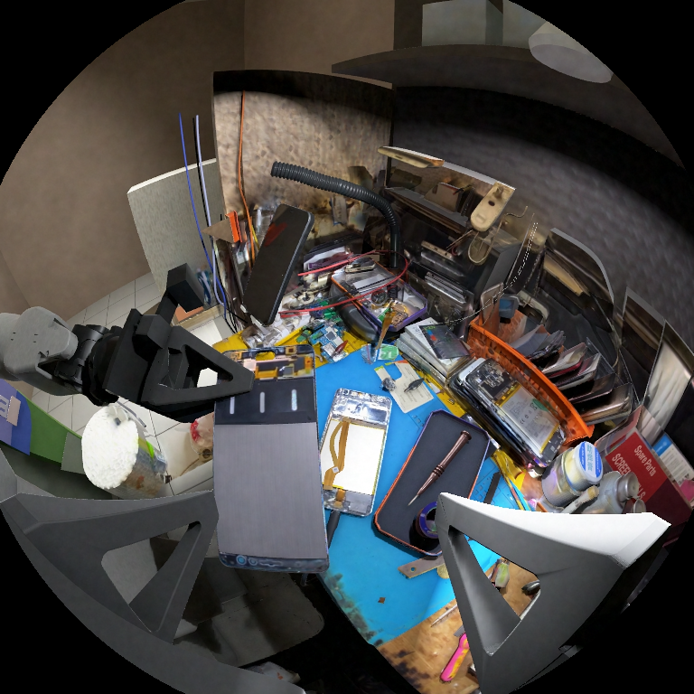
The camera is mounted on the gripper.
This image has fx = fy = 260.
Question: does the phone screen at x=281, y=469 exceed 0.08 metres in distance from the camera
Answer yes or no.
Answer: yes

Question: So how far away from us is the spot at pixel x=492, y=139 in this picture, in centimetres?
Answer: 29.7 centimetres

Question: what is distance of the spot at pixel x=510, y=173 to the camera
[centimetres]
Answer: 31.0 centimetres

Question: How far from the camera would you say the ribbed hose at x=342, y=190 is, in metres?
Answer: 0.294 metres

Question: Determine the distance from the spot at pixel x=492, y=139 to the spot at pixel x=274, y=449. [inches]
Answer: 20.7 inches

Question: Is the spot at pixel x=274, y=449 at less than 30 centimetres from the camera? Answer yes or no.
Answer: yes

